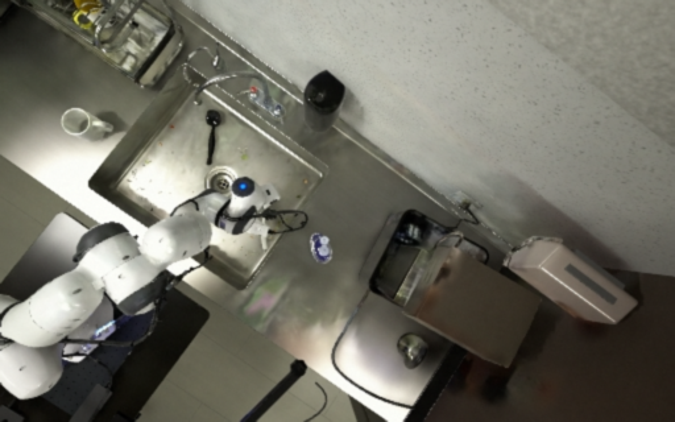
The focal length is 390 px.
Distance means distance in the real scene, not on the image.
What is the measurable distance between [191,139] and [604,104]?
1346 millimetres

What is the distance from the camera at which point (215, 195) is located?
1.187m

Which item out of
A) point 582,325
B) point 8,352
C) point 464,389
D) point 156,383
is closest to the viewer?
point 8,352

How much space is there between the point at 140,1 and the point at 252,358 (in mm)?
1794

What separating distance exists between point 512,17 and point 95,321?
127.6cm

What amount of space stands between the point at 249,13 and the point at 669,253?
1.094 metres

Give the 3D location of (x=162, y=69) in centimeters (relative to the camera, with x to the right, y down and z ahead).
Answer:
(-59.6, -48.3, 132.0)

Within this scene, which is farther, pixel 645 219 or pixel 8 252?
pixel 8 252

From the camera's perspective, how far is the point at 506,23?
518 mm

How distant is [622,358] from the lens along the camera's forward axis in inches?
31.99

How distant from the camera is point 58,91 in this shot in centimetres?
129.3

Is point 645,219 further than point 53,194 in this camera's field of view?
No

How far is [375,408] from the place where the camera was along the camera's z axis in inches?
53.59

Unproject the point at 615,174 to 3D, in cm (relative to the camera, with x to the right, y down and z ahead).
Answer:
(46.9, -6.1, 65.5)

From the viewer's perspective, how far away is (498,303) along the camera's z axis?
92.2 centimetres

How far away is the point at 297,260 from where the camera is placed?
1355mm

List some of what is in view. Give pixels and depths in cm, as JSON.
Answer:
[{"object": "black spoon", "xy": [212, 115], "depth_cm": 149.2}, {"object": "tap spout", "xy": [247, 73], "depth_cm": 107.1}, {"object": "white mug", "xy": [82, 125], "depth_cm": 128.9}, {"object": "dish rack", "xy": [129, 52], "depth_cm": 126.7}, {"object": "shiny silver container", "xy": [411, 347], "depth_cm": 130.5}]

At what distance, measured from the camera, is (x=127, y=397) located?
1.270m
